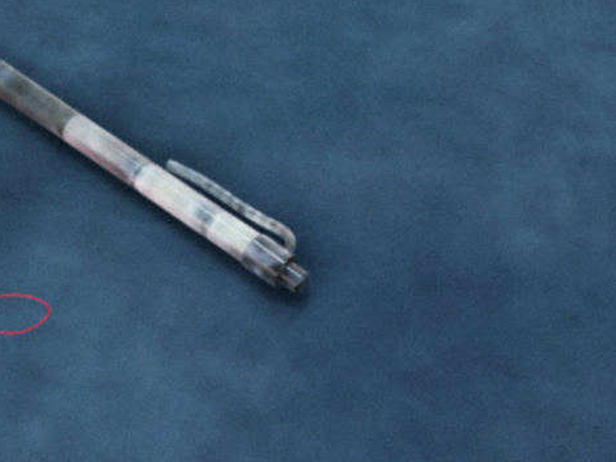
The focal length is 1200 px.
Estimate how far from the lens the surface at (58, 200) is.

The depth at the surface at (58, 200) is 348 mm.

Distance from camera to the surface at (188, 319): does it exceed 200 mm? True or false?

true

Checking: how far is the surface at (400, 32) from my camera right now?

Relative to the camera, the surface at (400, 32) sits at a depth of 391 mm.

